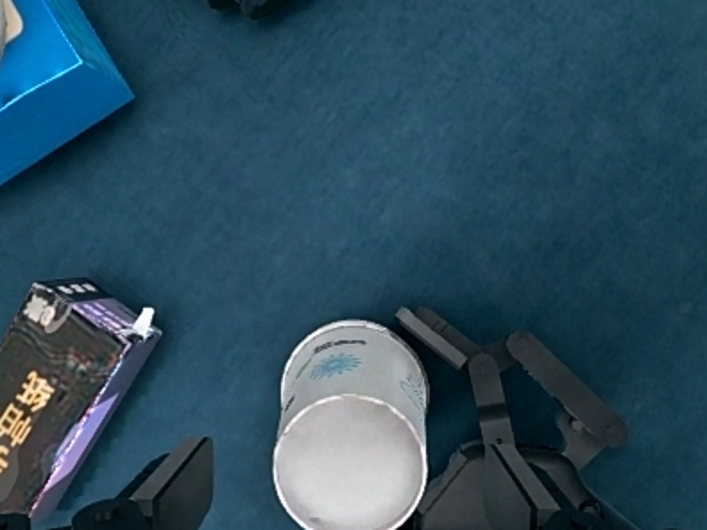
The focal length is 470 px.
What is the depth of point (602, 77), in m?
0.23
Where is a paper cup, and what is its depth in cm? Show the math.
Location: (337, 439)
Edges: (279, 429), (425, 435)
Span in pixels = √((425 - 279)² + (435 - 429)²) = 146 px
Real span ≈ 4.7 cm
Depth = focal length · real span / span in pixels = 470 · 4.7 / 146 = 15.1 cm
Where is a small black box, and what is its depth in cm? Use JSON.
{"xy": [58, 348], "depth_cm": 20.6}
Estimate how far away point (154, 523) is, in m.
0.10
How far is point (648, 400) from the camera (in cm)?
24.1
